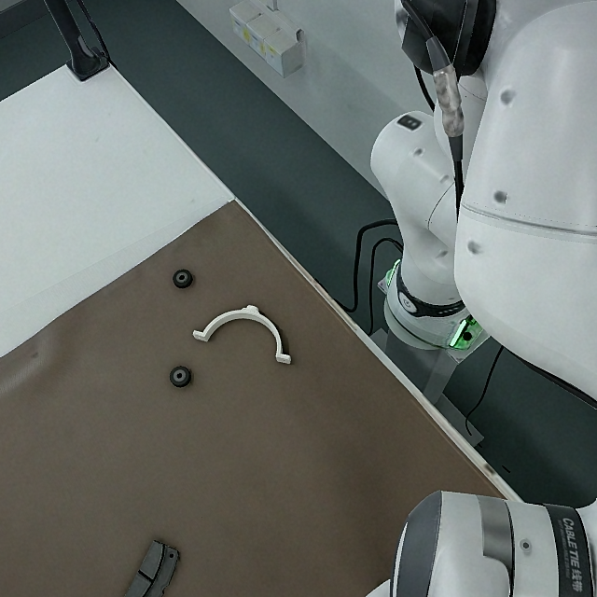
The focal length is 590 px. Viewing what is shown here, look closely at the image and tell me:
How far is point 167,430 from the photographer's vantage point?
853mm

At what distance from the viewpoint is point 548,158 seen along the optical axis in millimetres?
295

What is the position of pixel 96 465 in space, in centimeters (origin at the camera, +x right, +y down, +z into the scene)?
(-28.5, 23.6, 83.8)

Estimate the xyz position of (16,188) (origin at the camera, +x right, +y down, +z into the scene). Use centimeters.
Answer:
(-50.4, -19.6, 106.2)

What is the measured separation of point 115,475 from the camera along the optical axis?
2.726 feet

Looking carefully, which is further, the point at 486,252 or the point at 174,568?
the point at 174,568

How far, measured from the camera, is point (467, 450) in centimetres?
81.7

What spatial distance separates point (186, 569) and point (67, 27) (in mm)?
935

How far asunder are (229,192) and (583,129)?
79.2 centimetres

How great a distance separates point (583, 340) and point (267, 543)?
58.1 centimetres

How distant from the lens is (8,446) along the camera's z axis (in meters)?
0.86

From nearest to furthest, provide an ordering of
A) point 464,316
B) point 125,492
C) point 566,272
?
point 566,272 → point 125,492 → point 464,316

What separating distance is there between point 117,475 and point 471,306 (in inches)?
25.35

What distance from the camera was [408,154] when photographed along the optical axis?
67.9 centimetres

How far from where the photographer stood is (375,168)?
0.72 metres

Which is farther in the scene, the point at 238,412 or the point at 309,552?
the point at 238,412

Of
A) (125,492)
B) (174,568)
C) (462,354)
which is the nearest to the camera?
(174,568)

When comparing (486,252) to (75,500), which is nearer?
(486,252)

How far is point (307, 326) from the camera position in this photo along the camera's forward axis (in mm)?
909

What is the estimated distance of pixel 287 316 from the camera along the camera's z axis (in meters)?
0.92

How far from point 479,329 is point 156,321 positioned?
52.2cm

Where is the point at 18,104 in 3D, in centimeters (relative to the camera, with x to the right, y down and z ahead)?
(-54.2, -37.5, 114.9)

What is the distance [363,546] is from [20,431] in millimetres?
516
